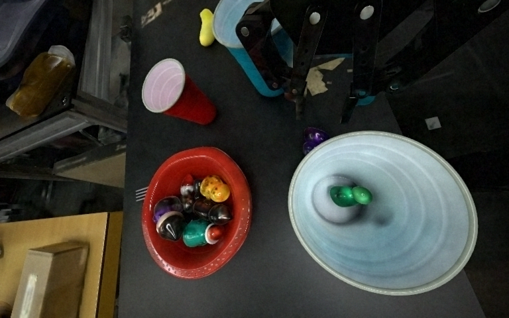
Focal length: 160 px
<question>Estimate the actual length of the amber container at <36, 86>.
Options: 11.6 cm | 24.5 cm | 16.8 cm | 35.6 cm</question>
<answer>16.8 cm</answer>
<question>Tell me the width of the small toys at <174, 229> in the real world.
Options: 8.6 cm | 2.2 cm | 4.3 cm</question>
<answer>4.3 cm</answer>
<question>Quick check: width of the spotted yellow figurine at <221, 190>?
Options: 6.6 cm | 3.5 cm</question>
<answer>3.5 cm</answer>
